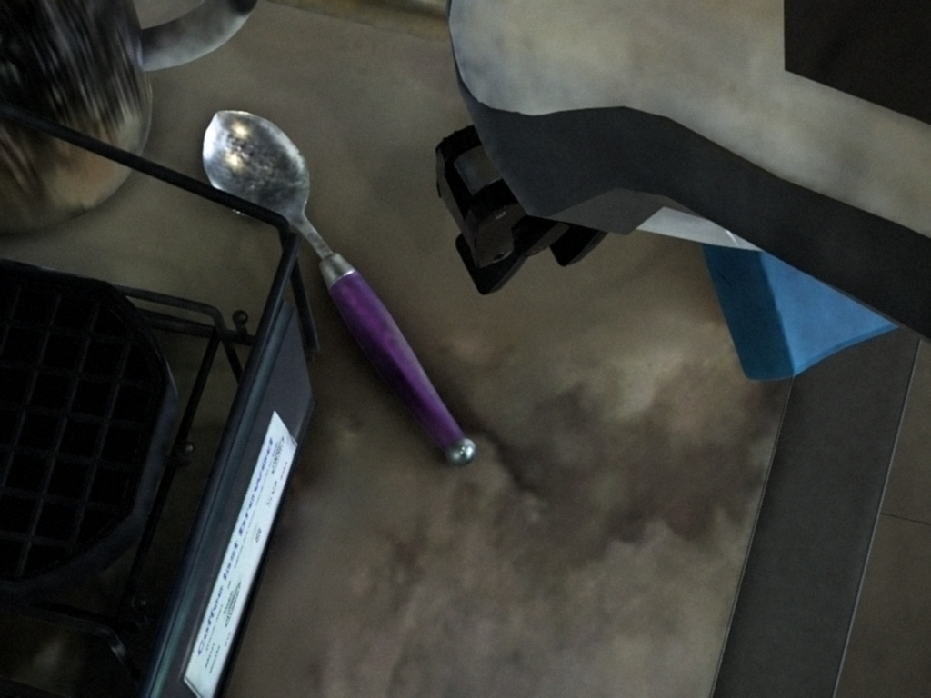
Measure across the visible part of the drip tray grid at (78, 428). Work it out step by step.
Physical span ≈ 4.4 cm
Opposite edges: (13, 428), (150, 428)
Apparent span = 150 − 13 = 137 px
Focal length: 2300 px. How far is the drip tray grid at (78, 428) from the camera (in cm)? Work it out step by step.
Depth = focal length × physical span ÷ apparent span = 2300 × 4.4 ÷ 137 = 73.9 cm
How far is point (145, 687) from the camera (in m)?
0.704
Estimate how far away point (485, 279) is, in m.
0.754
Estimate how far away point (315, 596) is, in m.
0.824
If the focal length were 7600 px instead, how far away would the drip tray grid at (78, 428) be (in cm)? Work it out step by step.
Depth = focal length × physical span ÷ apparent span = 7600 × 4.4 ÷ 137 = 244.1 cm
